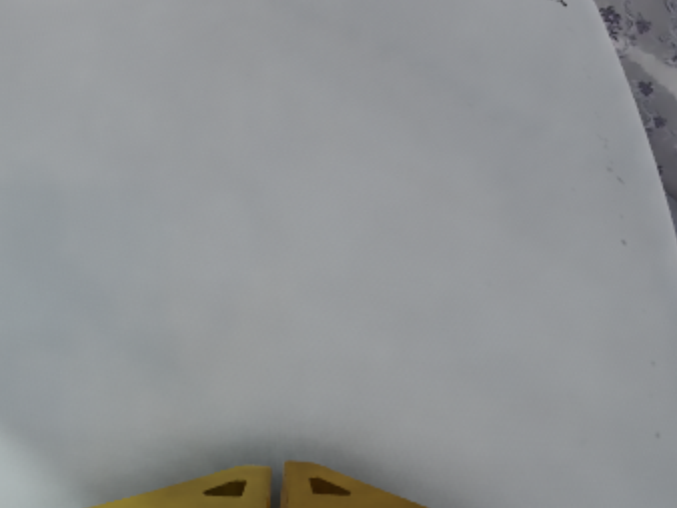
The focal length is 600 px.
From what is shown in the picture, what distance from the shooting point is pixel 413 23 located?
0.179m

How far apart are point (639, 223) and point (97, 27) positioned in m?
0.165

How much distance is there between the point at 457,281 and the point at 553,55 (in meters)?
0.102

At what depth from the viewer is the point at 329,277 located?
123 millimetres

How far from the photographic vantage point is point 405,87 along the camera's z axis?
160 millimetres

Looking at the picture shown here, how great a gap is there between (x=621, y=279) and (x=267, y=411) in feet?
0.297

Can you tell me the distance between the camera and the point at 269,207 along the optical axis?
0.131 m

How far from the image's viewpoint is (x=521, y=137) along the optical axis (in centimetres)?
15.7

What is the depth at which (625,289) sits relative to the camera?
0.134 m

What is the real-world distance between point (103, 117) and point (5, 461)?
87 millimetres

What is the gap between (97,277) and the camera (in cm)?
11.5

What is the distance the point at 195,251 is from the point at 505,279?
6.8cm

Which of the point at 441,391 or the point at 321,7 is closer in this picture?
the point at 441,391

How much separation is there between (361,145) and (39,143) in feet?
0.263

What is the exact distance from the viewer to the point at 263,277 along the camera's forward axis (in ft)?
0.397

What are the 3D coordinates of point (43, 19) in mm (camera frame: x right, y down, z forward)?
(-91, -75, 160)

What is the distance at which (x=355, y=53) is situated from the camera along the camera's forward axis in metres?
0.166

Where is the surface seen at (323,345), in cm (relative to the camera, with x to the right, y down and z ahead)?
(-0.3, 1.8, 11.5)

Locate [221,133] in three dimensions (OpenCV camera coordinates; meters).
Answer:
(-0.028, -0.030, 0.141)
